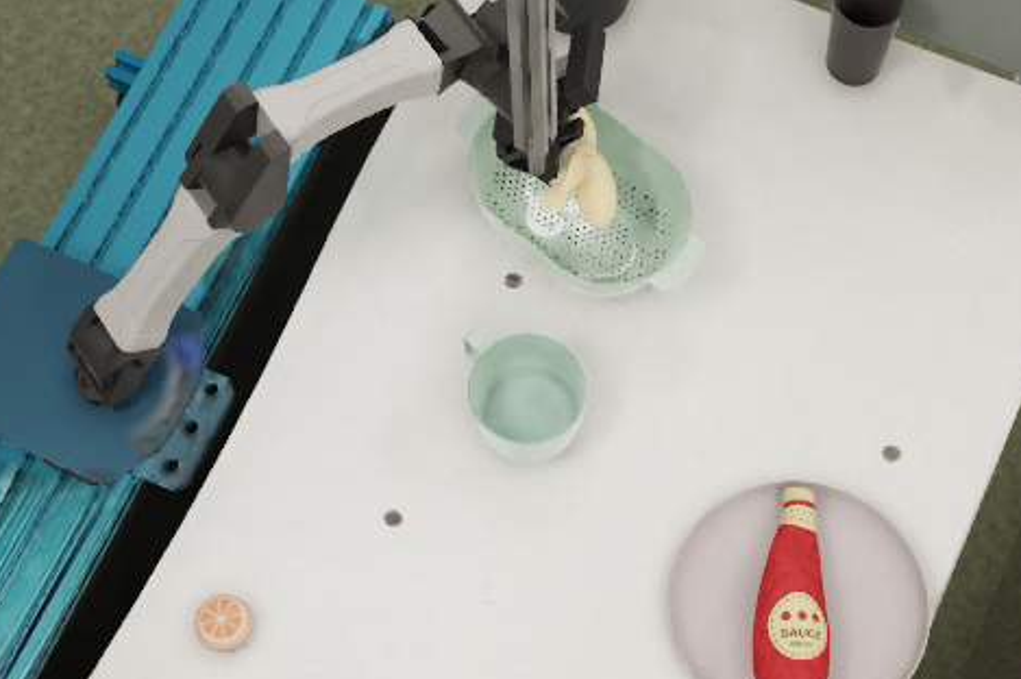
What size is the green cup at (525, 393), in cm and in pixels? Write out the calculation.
Physical span ~ 13.6 cm
Edges: (525, 331), (525, 461)
Span in the image = 461 - 331 = 130 px
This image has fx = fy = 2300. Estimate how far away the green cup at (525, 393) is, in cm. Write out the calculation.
Distance = focal length * physical span / span in the image = 2300 * 13.6 / 130 = 240.6 cm
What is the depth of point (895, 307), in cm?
248.7
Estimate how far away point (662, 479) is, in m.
2.425
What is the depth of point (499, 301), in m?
2.524
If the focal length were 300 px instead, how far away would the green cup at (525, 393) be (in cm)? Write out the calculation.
Distance = focal length * physical span / span in the image = 300 * 13.6 / 130 = 31.4 cm
